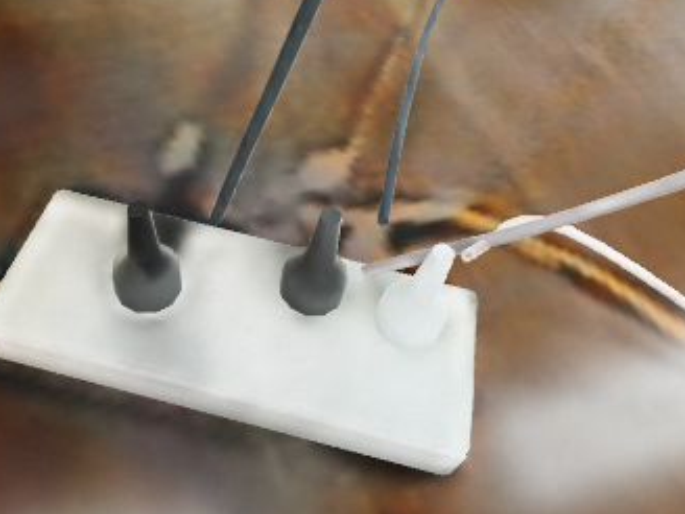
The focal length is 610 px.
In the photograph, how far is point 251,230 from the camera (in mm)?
386

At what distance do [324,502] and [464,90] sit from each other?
1.140 ft

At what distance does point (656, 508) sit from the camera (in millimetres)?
329

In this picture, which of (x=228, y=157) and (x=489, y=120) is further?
(x=489, y=120)

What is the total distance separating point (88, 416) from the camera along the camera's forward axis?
0.971 ft

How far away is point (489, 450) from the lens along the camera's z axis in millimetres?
330

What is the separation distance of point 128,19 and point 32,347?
31.8 cm

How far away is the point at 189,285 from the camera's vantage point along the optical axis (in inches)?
12.34

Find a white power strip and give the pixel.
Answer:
(393, 347)

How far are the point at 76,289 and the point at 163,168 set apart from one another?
0.130 meters

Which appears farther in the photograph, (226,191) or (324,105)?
(324,105)

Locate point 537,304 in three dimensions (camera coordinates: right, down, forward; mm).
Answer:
(119, 29, 394)

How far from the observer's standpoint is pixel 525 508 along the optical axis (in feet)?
1.033

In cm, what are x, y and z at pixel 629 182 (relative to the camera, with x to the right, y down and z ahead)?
(20.8, -5.4, 47.7)

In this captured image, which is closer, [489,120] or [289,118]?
[289,118]

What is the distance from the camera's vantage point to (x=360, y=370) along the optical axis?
30.4 centimetres

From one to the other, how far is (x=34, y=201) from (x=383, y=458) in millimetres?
260

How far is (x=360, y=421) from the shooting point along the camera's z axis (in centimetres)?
28.9
